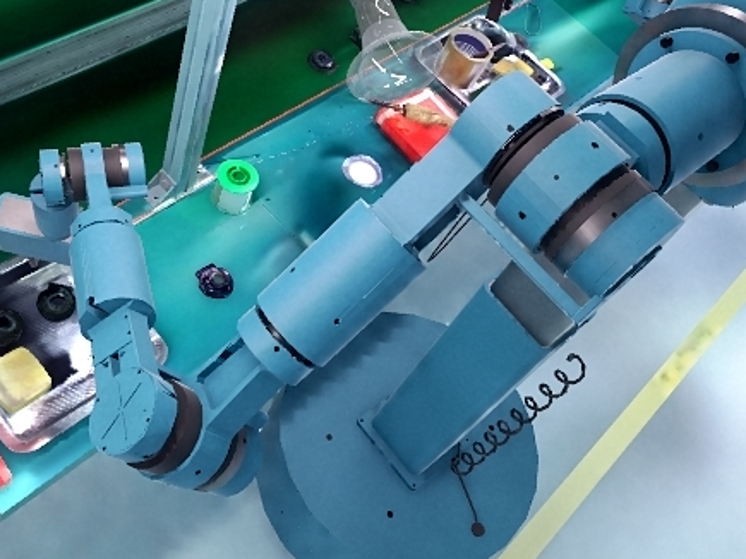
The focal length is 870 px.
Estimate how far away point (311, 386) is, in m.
1.772
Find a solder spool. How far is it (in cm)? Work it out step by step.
Location: (232, 184)
Opposite edges: (225, 214), (242, 161)
Size in the image = √((242 − 225)² + (214 − 161)²) = 56 px
True size ≈ 8.7 cm
Distance from the camera = focal length × true size / size in the image = 870 × 8.7 / 56 = 135.2 cm
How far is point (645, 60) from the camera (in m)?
0.827
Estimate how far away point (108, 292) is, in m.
0.757
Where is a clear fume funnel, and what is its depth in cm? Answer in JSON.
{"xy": [395, 48], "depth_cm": 158.6}
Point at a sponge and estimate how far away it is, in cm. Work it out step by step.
Location: (23, 376)
Opposite edges: (1, 356), (31, 402)
Size in the image = √((31 − 1)² + (402 − 356)²) = 55 px
True size ≈ 7.2 cm
Distance from the camera = focal length × true size / size in the image = 870 × 7.2 / 55 = 113.9 cm
